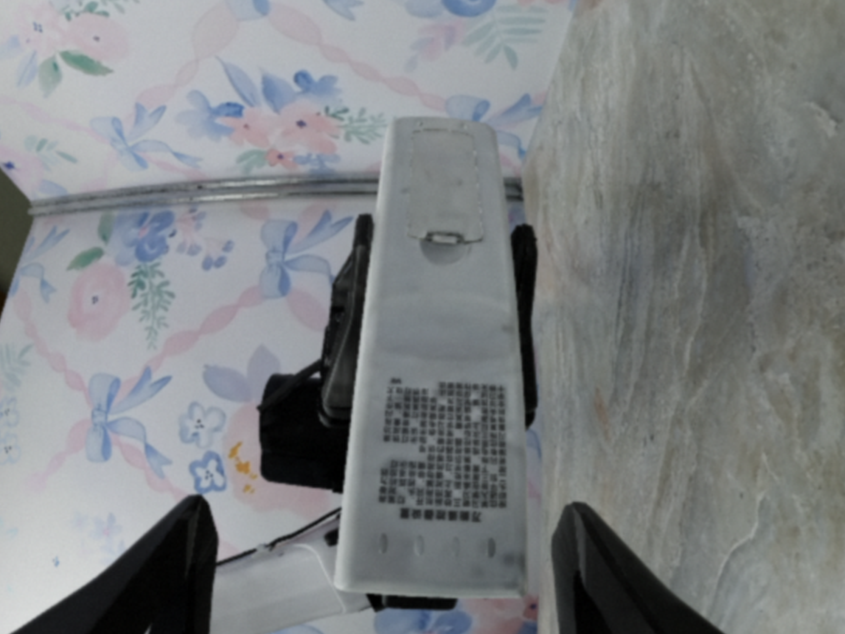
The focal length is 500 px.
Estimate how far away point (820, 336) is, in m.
0.15
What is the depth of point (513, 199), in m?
0.79
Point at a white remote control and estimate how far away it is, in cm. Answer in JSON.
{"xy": [455, 539], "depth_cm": 11.1}
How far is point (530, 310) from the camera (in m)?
0.17
